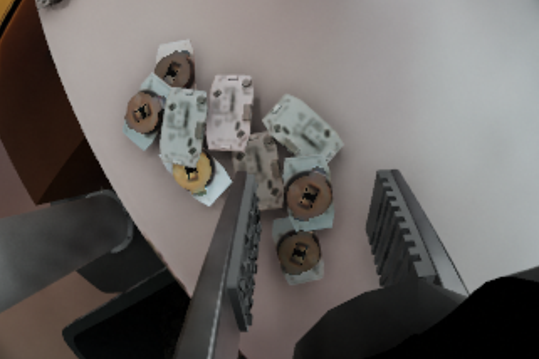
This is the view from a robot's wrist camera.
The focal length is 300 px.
**In the tool frame, what is the left/right and up/down move toward point (523, 208)?
a. left 0.115 m / up 0.030 m b. right 0.115 m / down 0.030 m c. right 0.115 m / up 0.030 m d. left 0.115 m / down 0.030 m**
b

**Determine whether point (128, 56) is positioned to the right of the gripper in the frame.
a. Yes b. No**
b

**To center point (180, 111) on the gripper's axis, what sideways and vertical motion is required?
a. left 0.052 m / up 0.016 m b. right 0.052 m / up 0.016 m**
a

**How far forward until the jaws are level with point (180, 111)?
a. 0.034 m b. 0.156 m c. 0.073 m**
a

**In the gripper frame, how far must I translate up or down so I'm aligned with point (128, 56)?
a. down 0.036 m b. up 0.036 m**
b

